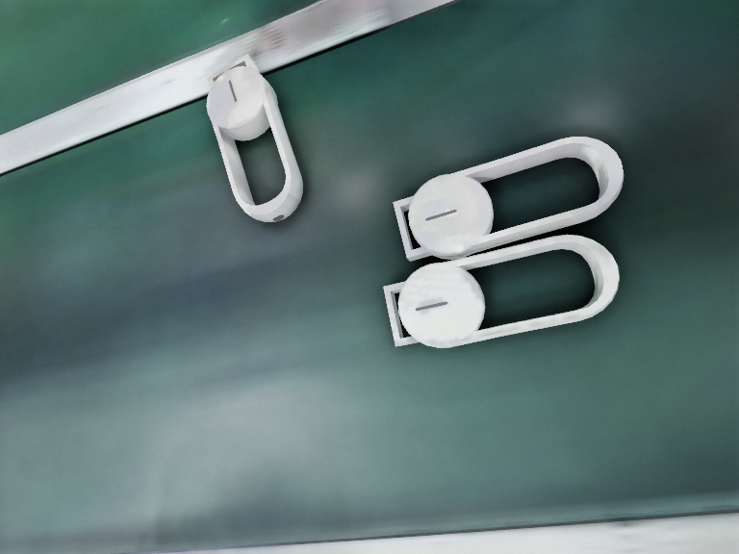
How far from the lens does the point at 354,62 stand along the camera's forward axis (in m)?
0.36

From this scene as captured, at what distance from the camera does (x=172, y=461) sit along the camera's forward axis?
35.6 cm

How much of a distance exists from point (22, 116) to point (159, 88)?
19.1 centimetres

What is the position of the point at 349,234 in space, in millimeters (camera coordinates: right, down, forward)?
(-17, -36, 340)

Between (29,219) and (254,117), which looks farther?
(29,219)

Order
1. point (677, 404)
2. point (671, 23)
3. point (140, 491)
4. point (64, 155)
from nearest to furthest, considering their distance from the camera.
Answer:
point (677, 404), point (671, 23), point (140, 491), point (64, 155)

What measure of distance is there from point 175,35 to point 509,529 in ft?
1.76

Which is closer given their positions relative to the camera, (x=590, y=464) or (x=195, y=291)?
(x=590, y=464)

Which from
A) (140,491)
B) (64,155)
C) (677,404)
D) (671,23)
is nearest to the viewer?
(677,404)

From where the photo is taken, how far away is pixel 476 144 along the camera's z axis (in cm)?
32.2

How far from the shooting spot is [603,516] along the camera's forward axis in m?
0.27

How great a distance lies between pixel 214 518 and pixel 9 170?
44.3 cm

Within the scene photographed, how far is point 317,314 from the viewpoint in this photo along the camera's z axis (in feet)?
1.11

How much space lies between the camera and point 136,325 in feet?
1.27

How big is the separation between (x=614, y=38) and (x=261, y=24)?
1.012 ft

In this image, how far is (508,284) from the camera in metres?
0.30

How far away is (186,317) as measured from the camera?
37.2 centimetres

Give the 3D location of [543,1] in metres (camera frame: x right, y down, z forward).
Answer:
(0.139, -0.220, 0.323)

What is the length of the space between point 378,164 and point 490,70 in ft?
0.38

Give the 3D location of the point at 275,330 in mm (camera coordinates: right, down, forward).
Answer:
(-80, 46, 346)

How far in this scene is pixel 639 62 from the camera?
29.7 cm

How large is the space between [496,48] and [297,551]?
0.43 meters

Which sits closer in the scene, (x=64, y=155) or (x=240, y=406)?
(x=240, y=406)
